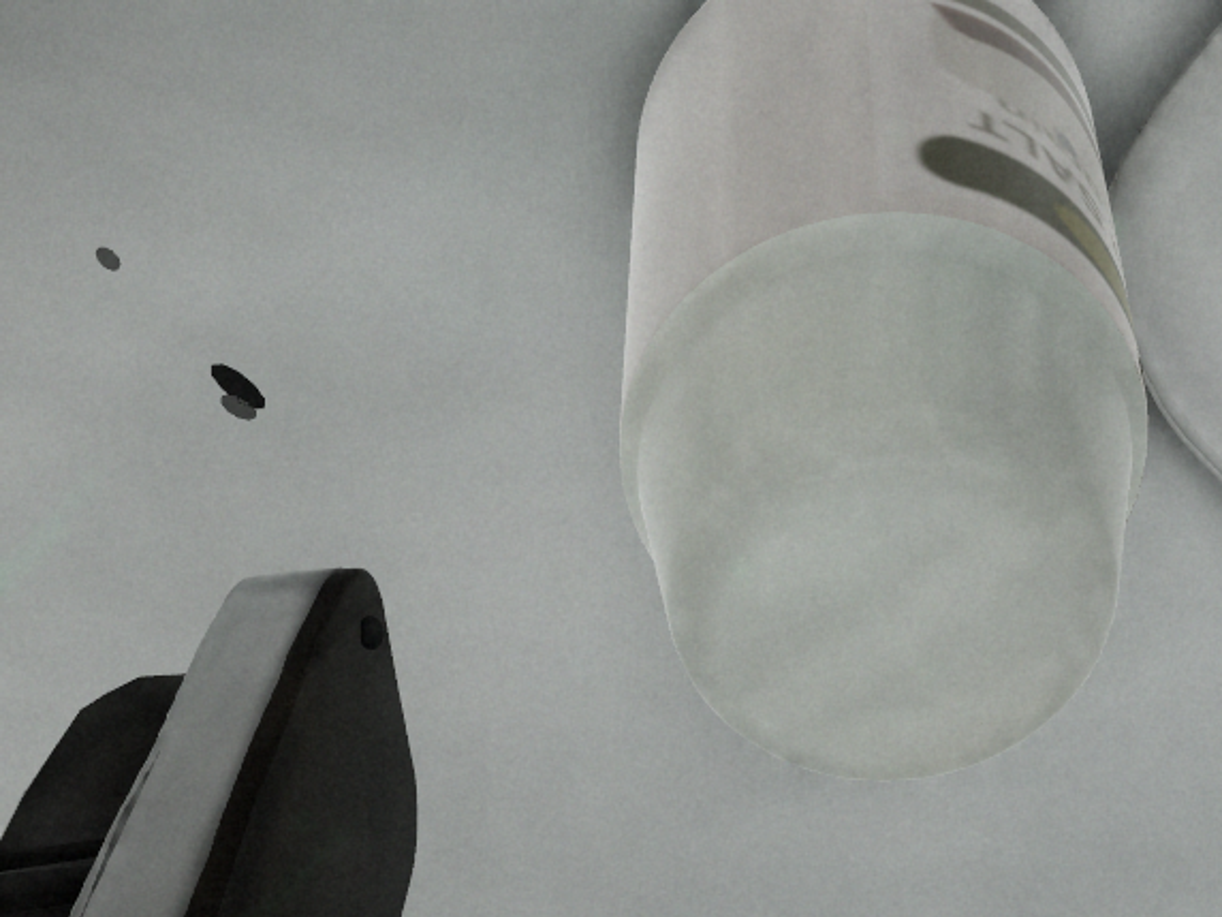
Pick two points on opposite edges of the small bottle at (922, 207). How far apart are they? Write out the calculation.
Physical span ≈ 3.7 cm
Edges: (632, 218), (1108, 200)
Apparent span = √((1108 − 632)² + (218 − 200)²) = 476 px
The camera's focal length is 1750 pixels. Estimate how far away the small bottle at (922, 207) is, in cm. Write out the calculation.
Distance = focal length × physical span ÷ apparent span = 1750 × 3.7 ÷ 476 = 13.6 cm
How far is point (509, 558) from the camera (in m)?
0.191
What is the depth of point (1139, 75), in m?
0.161
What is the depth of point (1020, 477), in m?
0.103
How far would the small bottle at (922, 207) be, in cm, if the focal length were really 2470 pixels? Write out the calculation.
Distance = focal length × physical span ÷ apparent span = 2470 × 3.7 ÷ 476 = 19.2 cm
